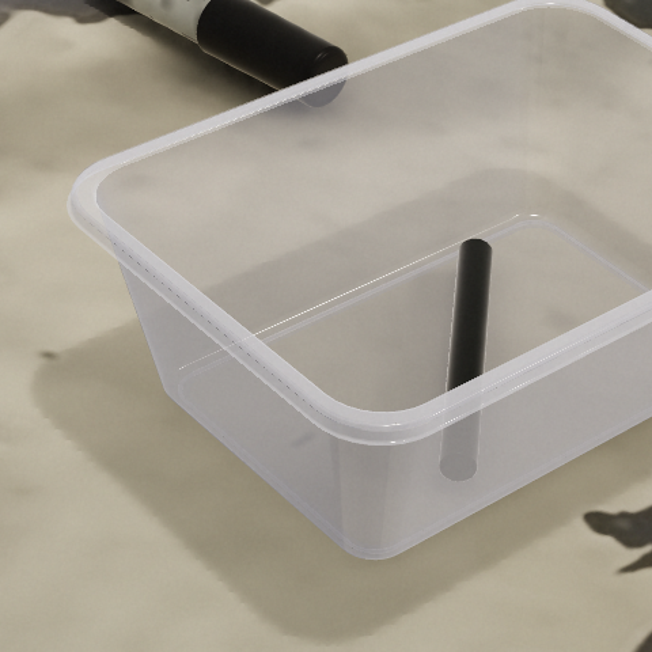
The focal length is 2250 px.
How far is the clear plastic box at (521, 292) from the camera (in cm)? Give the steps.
Actual size ≈ 11.5 cm
Endpoints: (388, 47), (603, 442)
Size in the image = √((603 - 388)² + (442 - 47)²) = 450 px
Distance = focal length · actual size / size in the image = 2250 · 11.5 / 450 = 57.5 cm
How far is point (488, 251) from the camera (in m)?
0.579
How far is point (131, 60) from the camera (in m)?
0.664
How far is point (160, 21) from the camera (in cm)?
67.0
